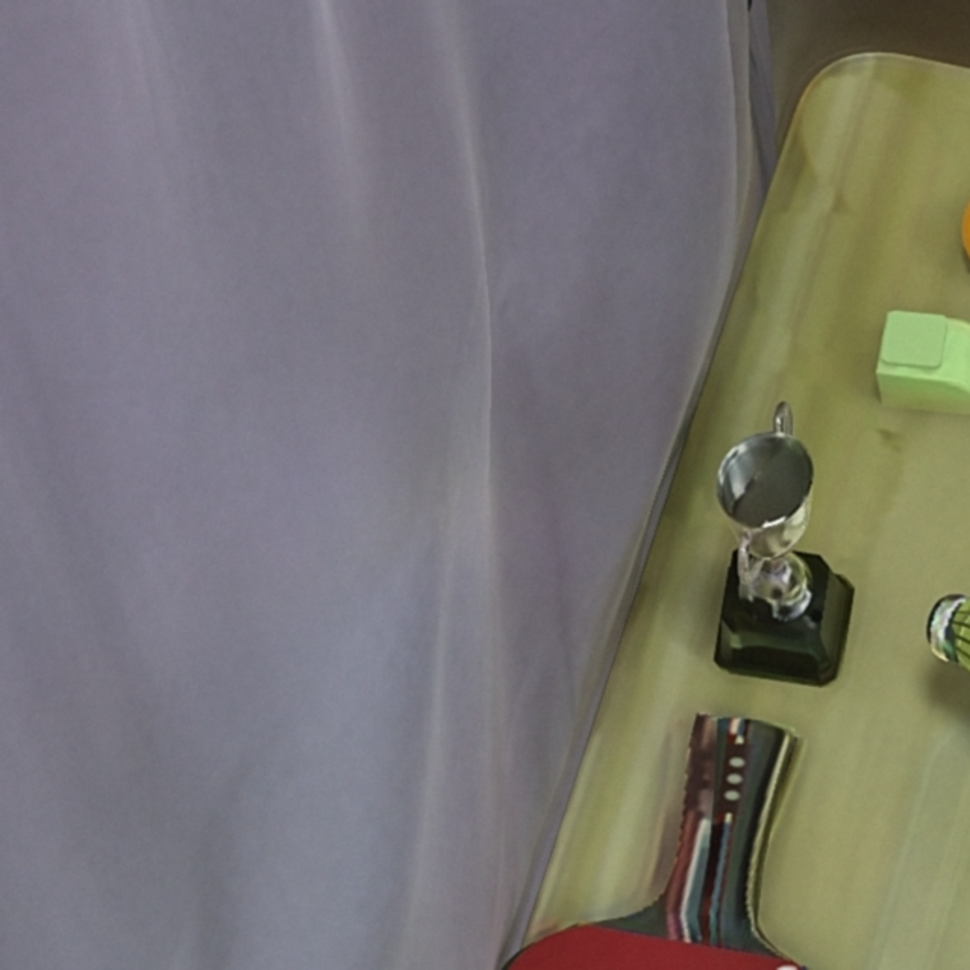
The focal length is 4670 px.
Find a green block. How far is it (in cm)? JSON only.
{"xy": [948, 375], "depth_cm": 213.2}
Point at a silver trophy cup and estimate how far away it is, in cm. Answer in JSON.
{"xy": [796, 597], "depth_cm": 205.6}
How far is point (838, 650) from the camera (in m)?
2.089
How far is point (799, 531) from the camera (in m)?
1.988
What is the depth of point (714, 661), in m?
2.091
